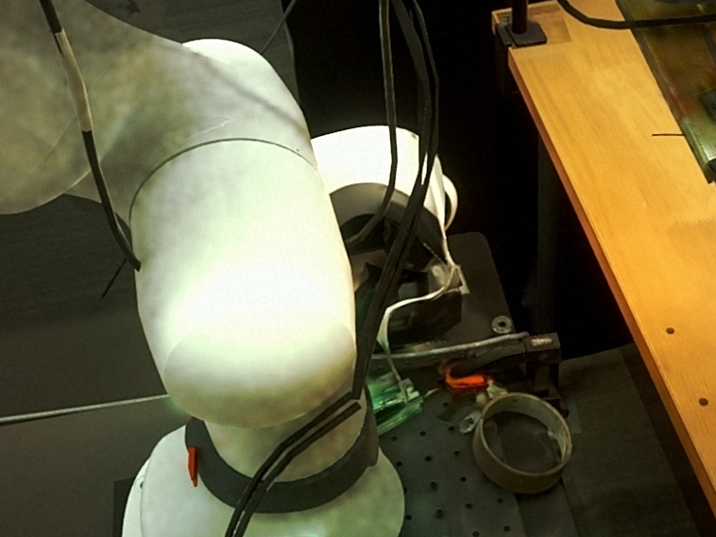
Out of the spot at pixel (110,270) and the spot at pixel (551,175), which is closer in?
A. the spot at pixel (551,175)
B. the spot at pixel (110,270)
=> A.
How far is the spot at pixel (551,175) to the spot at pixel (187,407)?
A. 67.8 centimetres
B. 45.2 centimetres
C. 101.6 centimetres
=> C.
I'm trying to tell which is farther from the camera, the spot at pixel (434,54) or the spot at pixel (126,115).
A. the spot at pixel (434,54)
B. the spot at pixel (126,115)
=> A.
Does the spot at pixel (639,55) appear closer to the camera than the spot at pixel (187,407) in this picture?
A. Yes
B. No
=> B.
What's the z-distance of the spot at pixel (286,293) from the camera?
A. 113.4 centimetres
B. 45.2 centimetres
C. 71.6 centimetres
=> B.
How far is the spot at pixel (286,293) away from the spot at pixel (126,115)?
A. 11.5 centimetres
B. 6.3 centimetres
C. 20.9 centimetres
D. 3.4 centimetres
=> A.
